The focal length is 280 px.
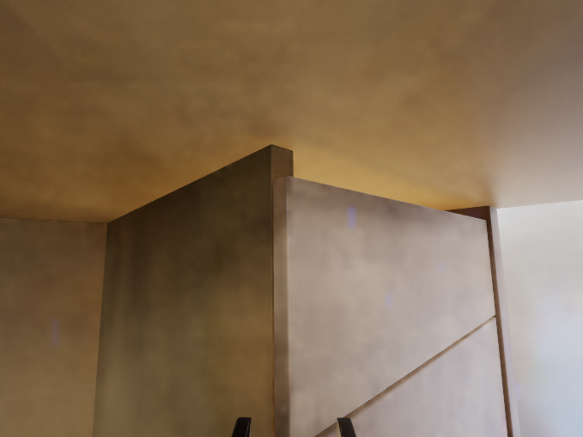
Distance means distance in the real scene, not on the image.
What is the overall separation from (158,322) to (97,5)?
0.290 m

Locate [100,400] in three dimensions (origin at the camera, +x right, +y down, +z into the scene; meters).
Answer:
(-0.344, 0.327, 0.503)

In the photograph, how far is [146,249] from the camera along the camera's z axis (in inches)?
13.63

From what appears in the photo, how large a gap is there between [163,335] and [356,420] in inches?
7.86

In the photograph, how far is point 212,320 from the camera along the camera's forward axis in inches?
7.95

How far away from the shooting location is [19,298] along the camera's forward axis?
488mm

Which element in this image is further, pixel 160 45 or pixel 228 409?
pixel 228 409

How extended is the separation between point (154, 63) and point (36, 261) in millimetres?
602

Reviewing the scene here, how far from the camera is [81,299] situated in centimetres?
54.4

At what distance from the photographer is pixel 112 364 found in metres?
0.443

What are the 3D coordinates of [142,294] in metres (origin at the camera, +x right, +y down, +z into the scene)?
(-0.183, 0.094, 0.343)

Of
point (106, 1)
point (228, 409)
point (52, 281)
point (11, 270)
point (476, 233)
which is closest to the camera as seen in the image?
point (106, 1)

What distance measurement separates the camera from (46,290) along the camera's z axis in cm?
51.2

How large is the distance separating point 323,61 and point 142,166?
164mm

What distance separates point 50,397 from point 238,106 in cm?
67.2

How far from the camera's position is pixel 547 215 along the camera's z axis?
2.114 feet

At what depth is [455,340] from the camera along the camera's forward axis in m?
0.285

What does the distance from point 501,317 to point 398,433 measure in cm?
30.5

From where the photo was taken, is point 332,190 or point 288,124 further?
point 332,190

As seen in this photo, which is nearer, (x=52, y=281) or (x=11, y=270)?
(x=11, y=270)

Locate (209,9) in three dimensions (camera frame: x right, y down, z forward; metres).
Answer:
(-0.021, -0.055, 0.071)

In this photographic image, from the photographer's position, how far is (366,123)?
137mm

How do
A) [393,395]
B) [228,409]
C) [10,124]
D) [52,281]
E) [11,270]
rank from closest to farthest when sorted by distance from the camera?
1. [10,124]
2. [228,409]
3. [393,395]
4. [11,270]
5. [52,281]
